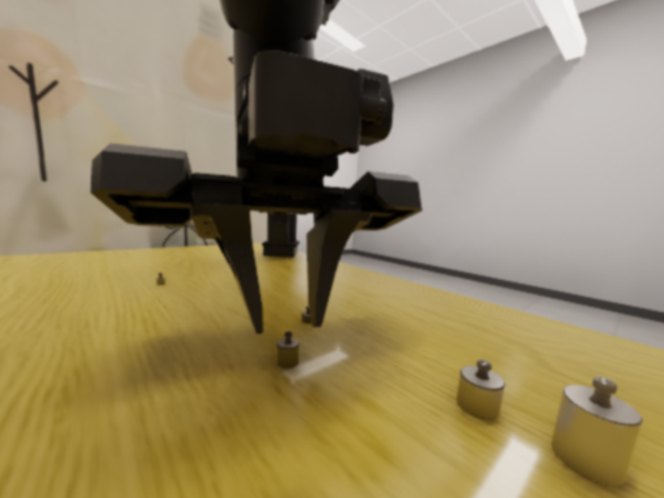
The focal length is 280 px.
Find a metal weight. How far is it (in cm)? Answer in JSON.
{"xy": [287, 353], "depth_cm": 16.8}
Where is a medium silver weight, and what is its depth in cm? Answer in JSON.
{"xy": [484, 394], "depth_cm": 13.3}
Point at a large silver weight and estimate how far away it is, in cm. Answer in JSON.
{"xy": [600, 444], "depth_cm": 10.4}
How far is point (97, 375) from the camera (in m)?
0.154
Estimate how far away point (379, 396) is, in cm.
14.9
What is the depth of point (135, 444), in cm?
11.2
